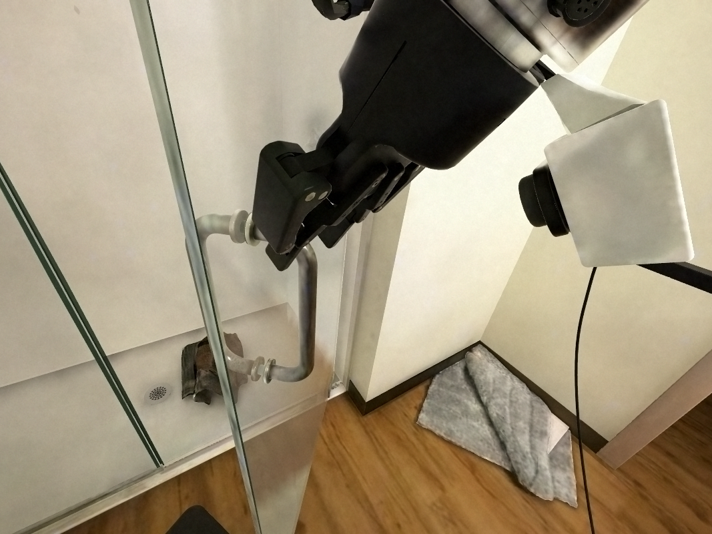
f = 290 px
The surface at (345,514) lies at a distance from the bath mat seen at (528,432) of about 85 cm.
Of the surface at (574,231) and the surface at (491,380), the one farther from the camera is the surface at (491,380).
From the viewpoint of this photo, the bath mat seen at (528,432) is 129 cm away.
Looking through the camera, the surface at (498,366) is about 156 cm away.
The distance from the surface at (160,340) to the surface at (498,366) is 181 cm.
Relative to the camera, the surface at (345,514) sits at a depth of 100 cm.
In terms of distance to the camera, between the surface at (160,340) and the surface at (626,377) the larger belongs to the surface at (160,340).
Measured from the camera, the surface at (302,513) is 98 cm away.
